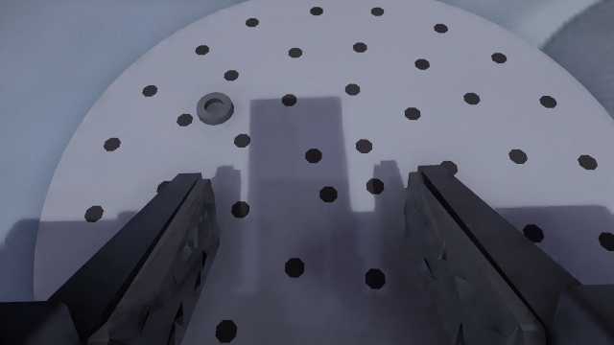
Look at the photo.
Query: Tell me the distance from the viewpoint to the surface at (395, 324). In cm, please. No need to be exact.
Result: approx. 8 cm
Query: Find the distance between the surface at (61, 11) and the camera. In cm, please. No need to be exact.
Result: approx. 14 cm
Query: Distance of the surface at (383, 331) from the lens in cm? No need to be exact.
Result: approx. 8 cm
Query: I want to know how far the surface at (123, 97) is from the camera. In cm, please. No need to be exact.
Result: approx. 12 cm
Query: quick check: the surface at (41, 218) or the surface at (48, 1) closer to cam?
Result: the surface at (41, 218)
Query: how far away is the surface at (48, 1) from the surface at (383, 331)
In cm, please. No need to be exact.
Result: approx. 18 cm
Query: What distance is the surface at (268, 327) from the camera at in cm? No need to be exact.
Result: approx. 8 cm
Query: Based on this photo, what's the distance between the surface at (61, 11) and the surface at (268, 327) in cm? No need to be exact.
Result: approx. 15 cm
